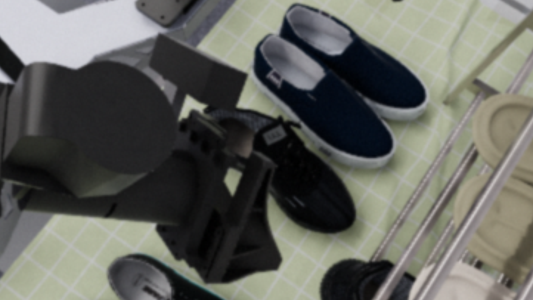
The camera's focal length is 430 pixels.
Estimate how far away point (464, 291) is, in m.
0.412
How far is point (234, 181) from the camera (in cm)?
67.1
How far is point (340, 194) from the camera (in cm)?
62.7
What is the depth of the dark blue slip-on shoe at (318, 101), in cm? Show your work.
True size: about 26.1 cm
Edge pixels: (258, 41), (382, 165)
Size in pixels = sqrt((382 - 258)^2 + (165 - 41)^2) = 175 px
Distance = focal length * true size / size in pixels = 430 * 26.1 / 175 = 64.1 cm
